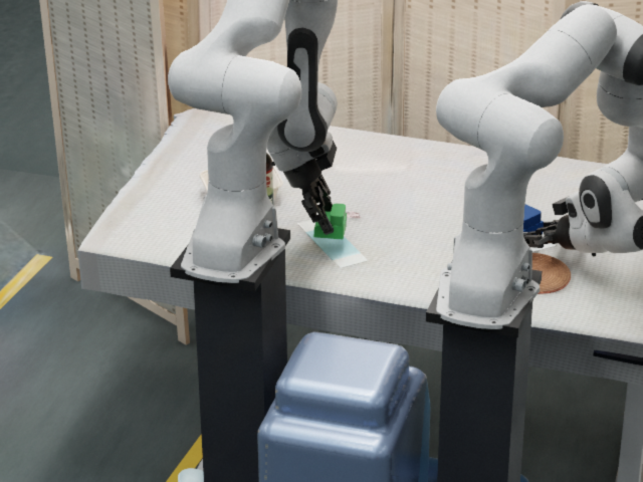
Input: What distance separates the green block seen at (x=339, y=225) from the camera? Answer in m. Round it.
Output: 3.6
Input: Tell which is farther away: the surface at (x=502, y=28) or the surface at (x=547, y=160).
Output: surface at (x=502, y=28)
Input: Find out if the surface at (x=93, y=87) is farther than 7 m from the camera
Output: no
Input: dist the green block seen at (x=339, y=225) to the surface at (x=186, y=152)? Answer in m. Round it.
Output: 0.6
Input: How far into the scene is the surface at (x=466, y=277), counting from the camera? Answer in m. Round it.
Output: 3.0
Input: What distance is the surface at (x=186, y=152) from the camera at? Answer in m. Round it.
Output: 4.1
Input: Where along the depth axis is the surface at (x=71, y=201), counting from the camera? Answer in m. Round it.
Output: 4.8
